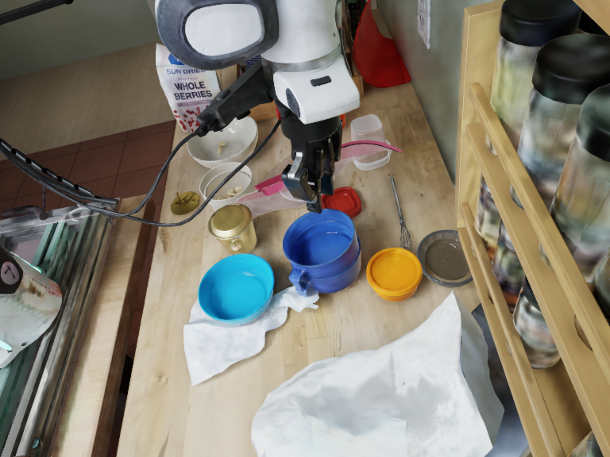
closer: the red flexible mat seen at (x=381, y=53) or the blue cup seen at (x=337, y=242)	the blue cup
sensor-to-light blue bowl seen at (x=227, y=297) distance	69.7 cm
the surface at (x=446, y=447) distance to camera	38.8 cm
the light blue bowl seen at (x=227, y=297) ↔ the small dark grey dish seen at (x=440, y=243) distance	33.3 cm
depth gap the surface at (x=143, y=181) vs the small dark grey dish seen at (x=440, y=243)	171.3 cm
